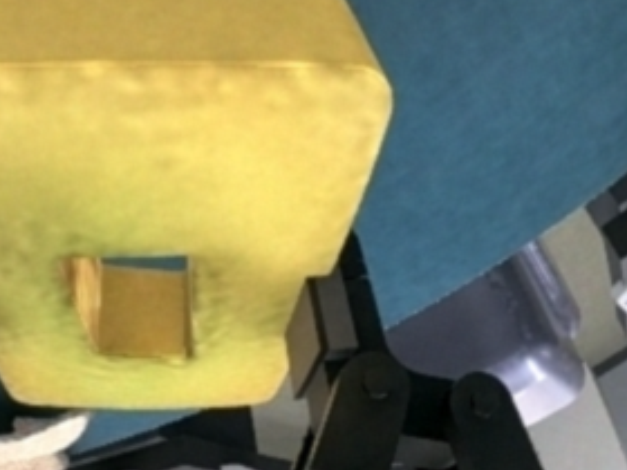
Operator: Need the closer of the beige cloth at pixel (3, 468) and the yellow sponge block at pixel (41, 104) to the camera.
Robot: The yellow sponge block.
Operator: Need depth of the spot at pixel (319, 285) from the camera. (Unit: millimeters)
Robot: 104 millimeters.
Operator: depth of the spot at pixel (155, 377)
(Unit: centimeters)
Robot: 13.0 centimeters.
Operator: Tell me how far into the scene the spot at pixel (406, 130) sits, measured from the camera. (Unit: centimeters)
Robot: 21.8 centimeters.
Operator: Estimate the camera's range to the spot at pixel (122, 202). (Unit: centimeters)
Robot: 8.0 centimeters.
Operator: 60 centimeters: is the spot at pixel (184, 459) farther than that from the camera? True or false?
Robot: False.
